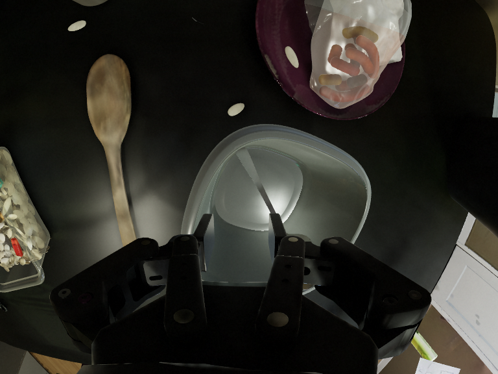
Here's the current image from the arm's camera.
The picture puts the wooden spoon @ (105, 92) at a depth of 19.7 cm.
In the tool frame, the steel teaspoon @ (251, 171) is offset from the fingertips by 0.7 cm to the right, 2.0 cm up and 9.3 cm forward.
The surface at (242, 23) lies roughly 19.5 cm from the fingertips.
Measured against the claw, the wooden spoon @ (105, 92) lies left.
Taken left-right from the claw, the surface at (6, 112) is located 27.8 cm to the left.
In the eye-in-hand camera, the up/down gap between the gripper's aim and the wooden spoon @ (105, 92) is 10.6 cm up.
The lateral shift required before the jaws line up with the surface at (424, 115) is 26.9 cm to the right.
